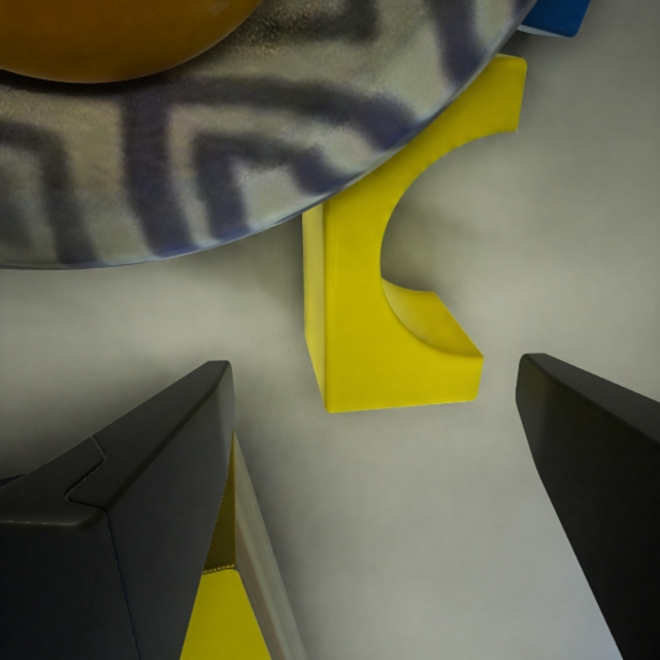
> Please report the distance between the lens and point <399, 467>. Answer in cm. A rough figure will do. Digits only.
16
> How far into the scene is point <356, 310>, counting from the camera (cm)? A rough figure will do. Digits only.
10
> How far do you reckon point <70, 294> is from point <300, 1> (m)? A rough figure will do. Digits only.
0.07
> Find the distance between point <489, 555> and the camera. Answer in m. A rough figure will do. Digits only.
0.18
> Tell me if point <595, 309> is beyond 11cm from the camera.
Yes
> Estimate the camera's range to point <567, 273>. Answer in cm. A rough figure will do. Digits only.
14
